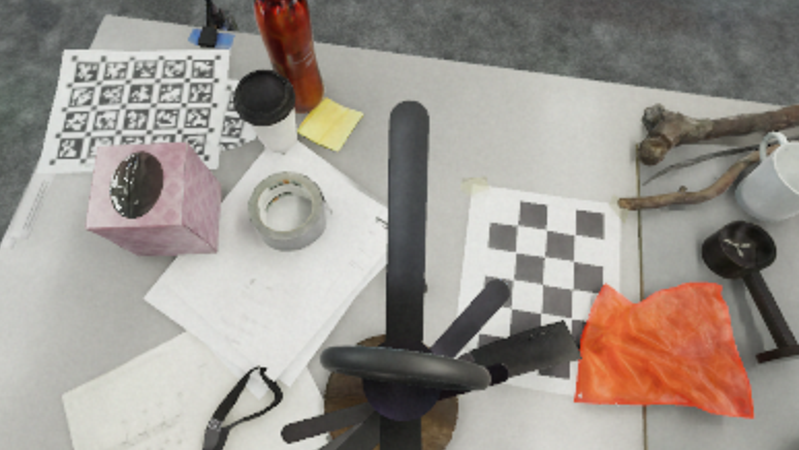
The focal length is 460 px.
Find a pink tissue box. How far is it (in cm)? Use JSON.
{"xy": [129, 193], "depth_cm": 54.9}
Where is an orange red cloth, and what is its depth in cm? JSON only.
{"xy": [667, 343], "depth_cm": 59.1}
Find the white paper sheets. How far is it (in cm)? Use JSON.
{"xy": [283, 294], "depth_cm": 63.6}
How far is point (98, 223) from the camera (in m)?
0.542
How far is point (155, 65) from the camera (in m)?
0.765
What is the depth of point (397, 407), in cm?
10.8
